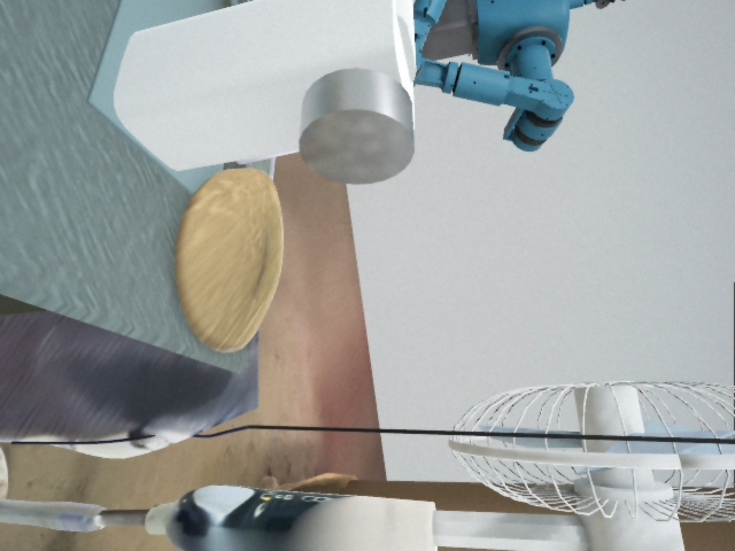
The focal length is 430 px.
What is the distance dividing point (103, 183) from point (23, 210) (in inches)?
2.94

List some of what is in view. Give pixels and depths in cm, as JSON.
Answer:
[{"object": "light brown wooden disc", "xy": [221, 277], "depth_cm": 45.7}]

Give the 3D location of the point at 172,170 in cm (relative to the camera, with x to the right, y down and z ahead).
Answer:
(-19.3, -10.4, 43.0)

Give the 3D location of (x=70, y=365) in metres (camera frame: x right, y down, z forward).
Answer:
(-0.443, 0.135, 0.647)

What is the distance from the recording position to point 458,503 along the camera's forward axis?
1.864 m

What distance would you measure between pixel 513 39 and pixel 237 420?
6.033 feet

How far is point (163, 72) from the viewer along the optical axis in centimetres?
35.7

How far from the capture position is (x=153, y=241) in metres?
0.402

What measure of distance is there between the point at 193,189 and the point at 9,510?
2.370ft

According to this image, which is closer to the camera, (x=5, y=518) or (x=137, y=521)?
(x=137, y=521)

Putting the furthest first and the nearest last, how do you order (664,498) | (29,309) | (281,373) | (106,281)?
(281,373) → (29,309) → (664,498) → (106,281)

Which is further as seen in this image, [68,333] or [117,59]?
[68,333]

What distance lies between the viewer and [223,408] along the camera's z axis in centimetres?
56.0

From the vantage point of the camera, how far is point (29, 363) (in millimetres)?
683

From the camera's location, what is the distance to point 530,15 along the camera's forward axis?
3.855 ft

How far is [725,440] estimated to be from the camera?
14.15 inches

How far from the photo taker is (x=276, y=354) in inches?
95.95

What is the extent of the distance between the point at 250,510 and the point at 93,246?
0.453m
